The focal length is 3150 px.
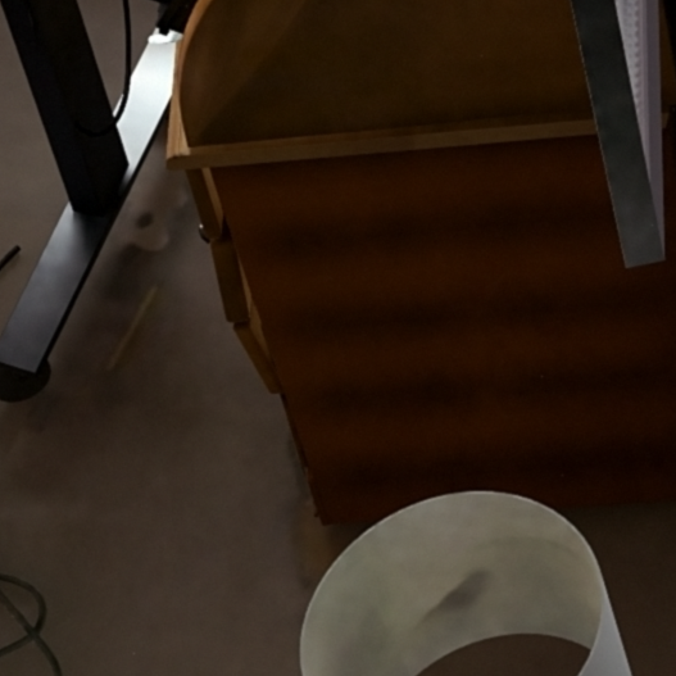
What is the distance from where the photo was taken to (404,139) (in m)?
3.490

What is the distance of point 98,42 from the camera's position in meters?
4.748

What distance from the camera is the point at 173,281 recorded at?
14.552 ft

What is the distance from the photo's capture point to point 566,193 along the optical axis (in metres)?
3.582

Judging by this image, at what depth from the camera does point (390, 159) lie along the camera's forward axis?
3.546 metres

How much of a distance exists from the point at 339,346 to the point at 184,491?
47.7 cm

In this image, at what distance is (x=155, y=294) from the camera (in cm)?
442.7

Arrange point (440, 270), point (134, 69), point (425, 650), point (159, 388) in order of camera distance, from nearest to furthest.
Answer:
1. point (425, 650)
2. point (440, 270)
3. point (159, 388)
4. point (134, 69)

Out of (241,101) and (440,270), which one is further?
(440,270)

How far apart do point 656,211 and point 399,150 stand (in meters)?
0.862

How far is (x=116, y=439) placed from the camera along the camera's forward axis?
168.59 inches

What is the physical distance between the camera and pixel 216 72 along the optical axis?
11.260 feet

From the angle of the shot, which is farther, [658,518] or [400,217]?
[658,518]

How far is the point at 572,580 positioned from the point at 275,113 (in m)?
1.047

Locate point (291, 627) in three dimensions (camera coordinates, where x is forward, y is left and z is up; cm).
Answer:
(404.5, 5.9, -37.3)

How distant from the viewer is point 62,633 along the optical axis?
410.3 cm

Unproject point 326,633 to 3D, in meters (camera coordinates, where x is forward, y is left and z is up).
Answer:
(2.518, 0.009, -0.236)

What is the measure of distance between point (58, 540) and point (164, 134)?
0.714 m

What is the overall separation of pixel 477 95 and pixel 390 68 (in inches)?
4.10

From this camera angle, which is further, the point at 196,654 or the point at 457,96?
the point at 196,654

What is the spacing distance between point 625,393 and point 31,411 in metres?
0.902

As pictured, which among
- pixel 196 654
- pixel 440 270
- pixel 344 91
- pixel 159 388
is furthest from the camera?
pixel 159 388

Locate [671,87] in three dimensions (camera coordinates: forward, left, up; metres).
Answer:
(3.433, -0.362, 0.272)
